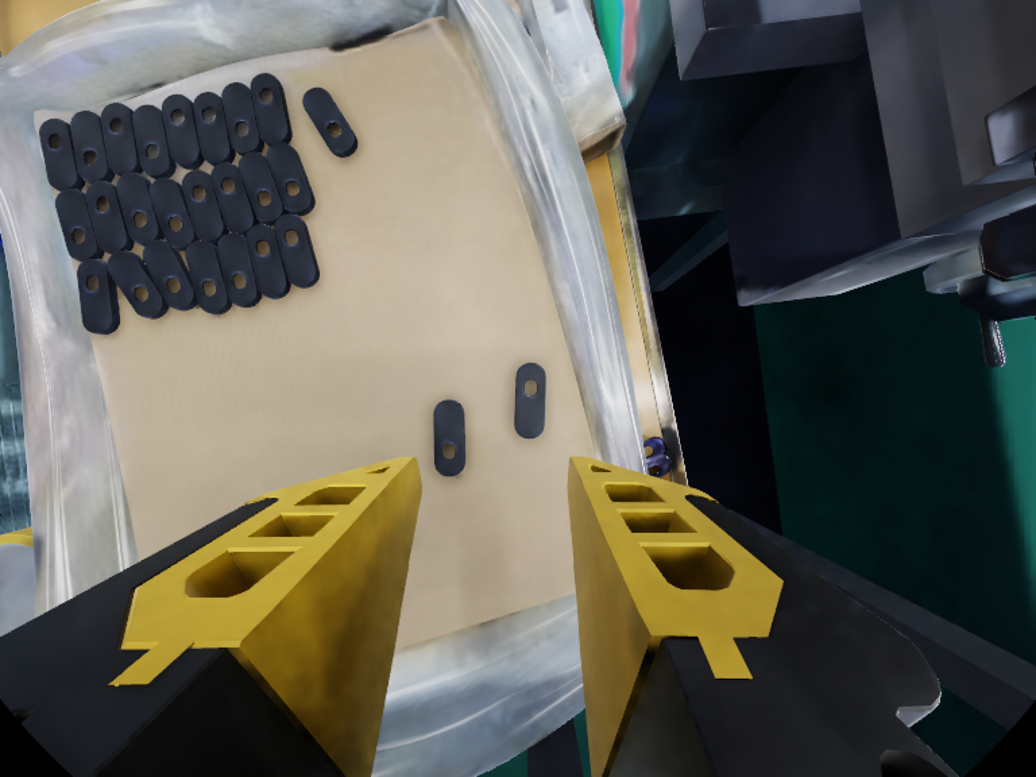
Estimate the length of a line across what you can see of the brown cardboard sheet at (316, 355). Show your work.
Physical size ≈ 30.2 cm
Endpoints: (106, 403), (554, 301)
Size in pixels = sqrt((554 - 106)^2 + (403 - 301)^2) = 459 px
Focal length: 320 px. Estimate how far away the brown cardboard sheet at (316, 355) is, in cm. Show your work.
Depth = focal length * physical size / size in pixels = 320 * 30.2 / 459 = 21.1 cm
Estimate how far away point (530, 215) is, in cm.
22.5
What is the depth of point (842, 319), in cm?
100.2
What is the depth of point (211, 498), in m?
0.21
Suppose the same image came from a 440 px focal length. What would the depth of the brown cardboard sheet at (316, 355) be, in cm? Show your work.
Depth = focal length * physical size / size in pixels = 440 * 30.2 / 459 = 28.9 cm
